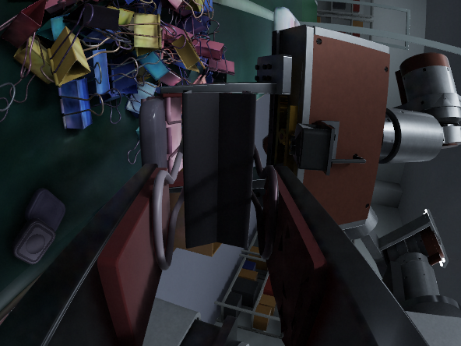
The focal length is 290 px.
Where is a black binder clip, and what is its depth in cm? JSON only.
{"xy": [208, 126], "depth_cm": 8.7}
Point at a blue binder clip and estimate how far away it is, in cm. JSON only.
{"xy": [76, 119], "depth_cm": 27.8}
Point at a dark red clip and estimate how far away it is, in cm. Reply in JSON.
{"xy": [33, 16], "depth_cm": 18.8}
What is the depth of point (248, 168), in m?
0.090
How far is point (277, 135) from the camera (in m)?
0.197
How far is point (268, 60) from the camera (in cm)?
17.9
